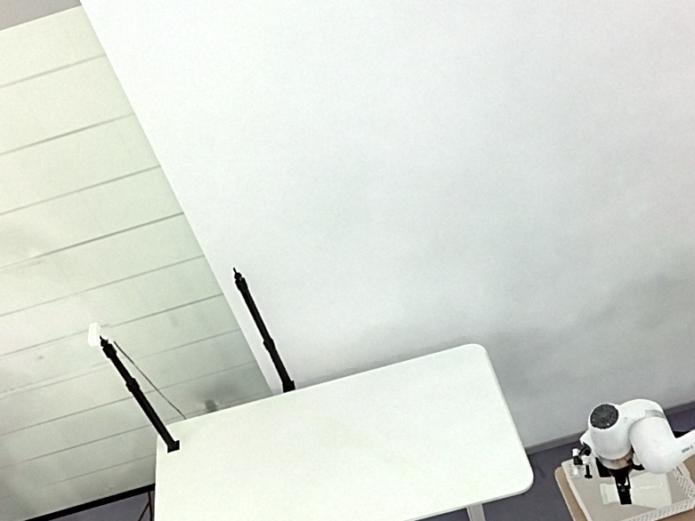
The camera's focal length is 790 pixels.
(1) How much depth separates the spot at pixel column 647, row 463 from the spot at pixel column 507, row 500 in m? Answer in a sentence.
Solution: Subtracting the depth of the spot at pixel column 647, row 463 from that of the spot at pixel column 507, row 500 gives 1.36 metres.
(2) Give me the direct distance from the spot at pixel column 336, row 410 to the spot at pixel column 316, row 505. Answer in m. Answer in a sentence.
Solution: Measured point to point, the spot at pixel column 336, row 410 and the spot at pixel column 316, row 505 are 0.34 metres apart.
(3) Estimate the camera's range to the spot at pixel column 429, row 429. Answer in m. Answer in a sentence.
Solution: The distance between the lens and the spot at pixel column 429, row 429 is 2.44 metres.
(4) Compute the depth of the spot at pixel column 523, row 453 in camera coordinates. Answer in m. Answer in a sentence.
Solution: The depth of the spot at pixel column 523, row 453 is 2.31 metres.
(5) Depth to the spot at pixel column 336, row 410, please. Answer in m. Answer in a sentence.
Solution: The distance from the camera to the spot at pixel column 336, row 410 is 2.57 metres.
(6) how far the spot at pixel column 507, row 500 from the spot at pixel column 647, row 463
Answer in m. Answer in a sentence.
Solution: The spot at pixel column 507, row 500 and the spot at pixel column 647, row 463 are 1.45 metres apart.
